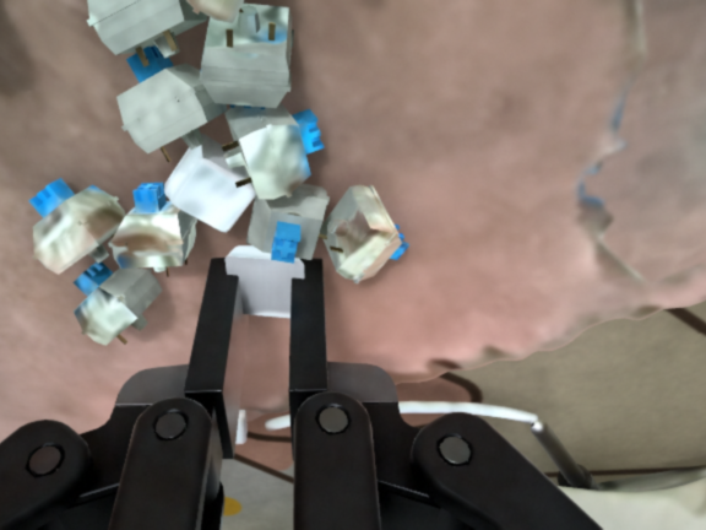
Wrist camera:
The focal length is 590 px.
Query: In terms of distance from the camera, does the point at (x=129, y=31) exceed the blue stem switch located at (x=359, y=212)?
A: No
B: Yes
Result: A
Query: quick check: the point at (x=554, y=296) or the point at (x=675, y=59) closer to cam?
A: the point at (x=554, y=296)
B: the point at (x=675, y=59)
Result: B
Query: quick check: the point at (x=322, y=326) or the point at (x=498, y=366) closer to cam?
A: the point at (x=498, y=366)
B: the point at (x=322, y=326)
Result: B
